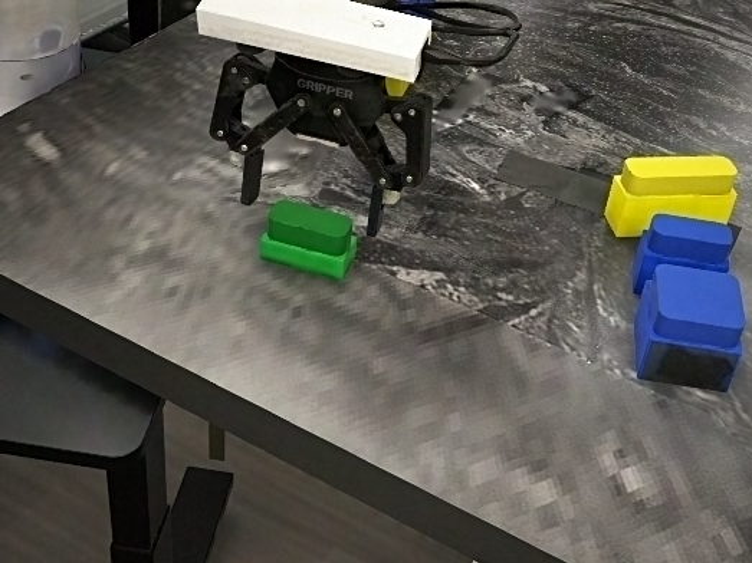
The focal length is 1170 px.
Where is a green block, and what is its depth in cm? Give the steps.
Pixel: (334, 252)
Endpoints: (267, 227), (355, 251)
Apparent size = sqrt((355 - 267)^2 + (251 - 227)^2) = 91 px
Real size: about 6.5 cm
Distance = focal length * real size / apparent size = 1170 * 6.5 / 91 = 83.6 cm
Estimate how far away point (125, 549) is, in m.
1.413
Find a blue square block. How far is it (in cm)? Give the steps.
Pixel: (682, 351)
Endpoints: (680, 386), (698, 268)
Apparent size = sqrt((698 - 680)^2 + (386 - 268)^2) = 119 px
Real size: about 8.2 cm
Distance = focal length * real size / apparent size = 1170 * 8.2 / 119 = 80.6 cm
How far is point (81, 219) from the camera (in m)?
0.848
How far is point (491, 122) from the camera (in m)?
1.029
